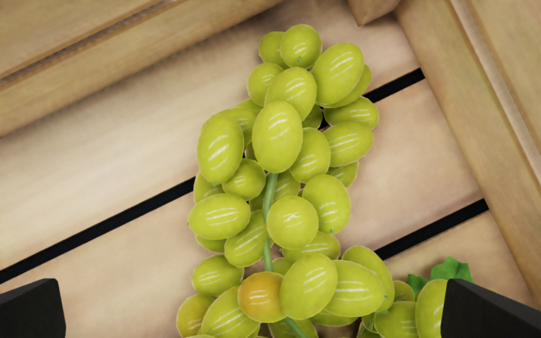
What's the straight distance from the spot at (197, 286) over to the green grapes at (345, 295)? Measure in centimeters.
7.7
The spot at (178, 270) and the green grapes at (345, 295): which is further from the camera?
spot at (178, 270)
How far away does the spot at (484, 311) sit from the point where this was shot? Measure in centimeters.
8.8
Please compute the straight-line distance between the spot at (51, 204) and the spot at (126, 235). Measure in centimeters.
4.1
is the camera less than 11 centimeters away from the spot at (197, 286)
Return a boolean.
false
